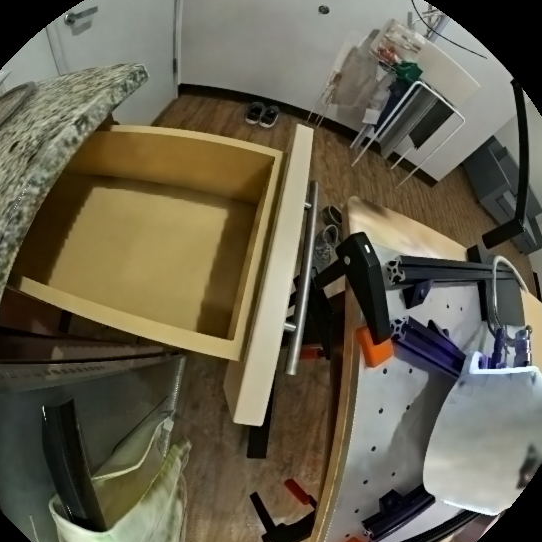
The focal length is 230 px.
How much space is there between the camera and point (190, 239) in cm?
22.5

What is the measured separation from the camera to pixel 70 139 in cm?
10.7

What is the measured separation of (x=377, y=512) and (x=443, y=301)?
269 millimetres

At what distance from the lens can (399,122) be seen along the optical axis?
3.850ft

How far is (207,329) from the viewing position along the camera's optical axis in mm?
200

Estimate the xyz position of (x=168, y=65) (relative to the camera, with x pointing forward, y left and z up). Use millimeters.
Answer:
(1015, 638, 1407)

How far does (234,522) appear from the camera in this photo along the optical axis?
58.8cm

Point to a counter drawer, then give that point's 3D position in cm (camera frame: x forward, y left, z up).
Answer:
[207, 271], at (21.8, 6.1, 0.0)

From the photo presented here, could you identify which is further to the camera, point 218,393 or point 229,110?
point 229,110

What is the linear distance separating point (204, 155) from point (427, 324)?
0.298 meters

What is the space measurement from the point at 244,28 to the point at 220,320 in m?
1.729

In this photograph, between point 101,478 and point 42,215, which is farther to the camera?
point 42,215

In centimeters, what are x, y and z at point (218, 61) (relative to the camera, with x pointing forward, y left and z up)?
(112.9, 32.3, 148.3)

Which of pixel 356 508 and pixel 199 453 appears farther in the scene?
pixel 199 453

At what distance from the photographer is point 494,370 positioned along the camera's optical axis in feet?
0.431

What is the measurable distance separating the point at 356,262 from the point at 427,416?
0.661ft

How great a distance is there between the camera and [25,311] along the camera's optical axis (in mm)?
128

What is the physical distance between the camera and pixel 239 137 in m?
1.307
